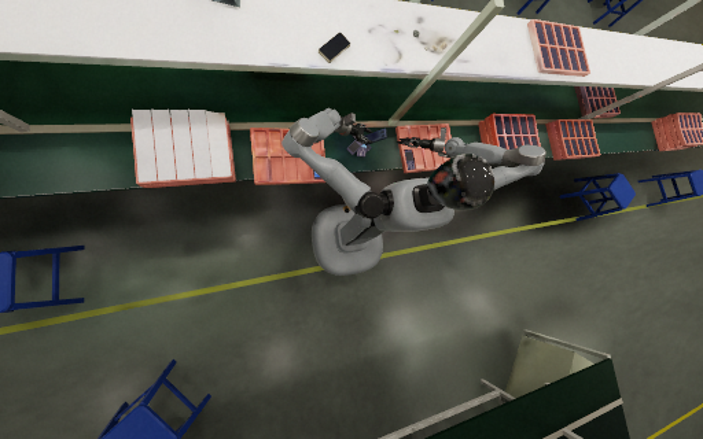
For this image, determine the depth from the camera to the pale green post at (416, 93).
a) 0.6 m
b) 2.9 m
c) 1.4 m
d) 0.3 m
c
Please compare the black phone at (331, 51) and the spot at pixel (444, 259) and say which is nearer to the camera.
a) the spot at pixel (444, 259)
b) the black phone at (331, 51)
b
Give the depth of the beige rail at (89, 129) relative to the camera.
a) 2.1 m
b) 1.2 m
b
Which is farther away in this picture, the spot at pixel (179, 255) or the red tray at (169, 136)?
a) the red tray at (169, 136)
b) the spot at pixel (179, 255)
b
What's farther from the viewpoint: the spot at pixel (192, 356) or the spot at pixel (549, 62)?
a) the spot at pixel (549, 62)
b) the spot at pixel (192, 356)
b
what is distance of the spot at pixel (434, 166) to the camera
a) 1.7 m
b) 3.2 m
a
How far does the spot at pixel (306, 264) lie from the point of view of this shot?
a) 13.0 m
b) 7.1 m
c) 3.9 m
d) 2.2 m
d
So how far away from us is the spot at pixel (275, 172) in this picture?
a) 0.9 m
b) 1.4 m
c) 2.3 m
b
